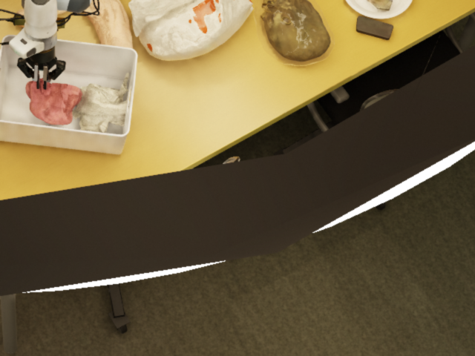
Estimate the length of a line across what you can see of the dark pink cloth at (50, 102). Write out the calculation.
Real span ≈ 11.8 cm
Opposite edges: (46, 123), (55, 83)
Span in pixels = √((55 − 46)² + (123 − 83)²) = 41 px
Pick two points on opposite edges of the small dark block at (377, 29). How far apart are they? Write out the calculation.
Real span ≈ 11.1 cm
Opposite edges: (356, 23), (391, 33)
Span in pixels = √((391 − 356)² + (33 − 23)²) = 36 px
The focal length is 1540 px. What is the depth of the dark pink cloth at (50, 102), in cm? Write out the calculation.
Distance from the camera = focal length × real span ÷ span in pixels = 1540 × 11.8 ÷ 41 = 443.2 cm
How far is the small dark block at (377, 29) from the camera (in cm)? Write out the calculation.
Distance from the camera = focal length × real span ÷ span in pixels = 1540 × 11.1 ÷ 36 = 474.8 cm
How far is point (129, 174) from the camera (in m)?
4.343
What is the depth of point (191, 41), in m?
4.429
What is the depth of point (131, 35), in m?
4.546
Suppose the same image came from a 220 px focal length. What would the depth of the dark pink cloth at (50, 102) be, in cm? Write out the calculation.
Distance from the camera = focal length × real span ÷ span in pixels = 220 × 11.8 ÷ 41 = 63.3 cm
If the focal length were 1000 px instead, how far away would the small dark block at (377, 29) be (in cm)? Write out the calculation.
Distance from the camera = focal length × real span ÷ span in pixels = 1000 × 11.1 ÷ 36 = 308.3 cm
